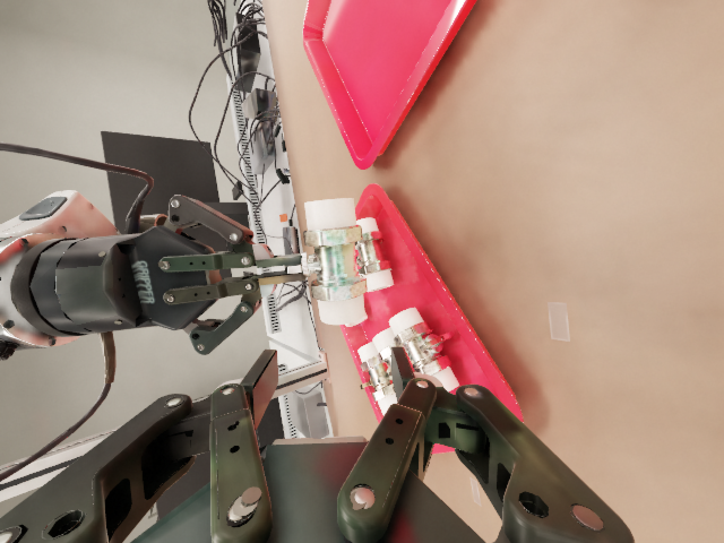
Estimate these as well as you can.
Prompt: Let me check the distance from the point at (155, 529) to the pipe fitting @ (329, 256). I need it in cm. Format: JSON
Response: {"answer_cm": 17.0}

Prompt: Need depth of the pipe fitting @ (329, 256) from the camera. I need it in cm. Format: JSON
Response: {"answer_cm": 21.4}

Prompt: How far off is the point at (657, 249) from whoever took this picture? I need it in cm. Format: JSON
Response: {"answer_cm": 17.0}

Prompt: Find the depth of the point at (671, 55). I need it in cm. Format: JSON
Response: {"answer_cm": 15.6}

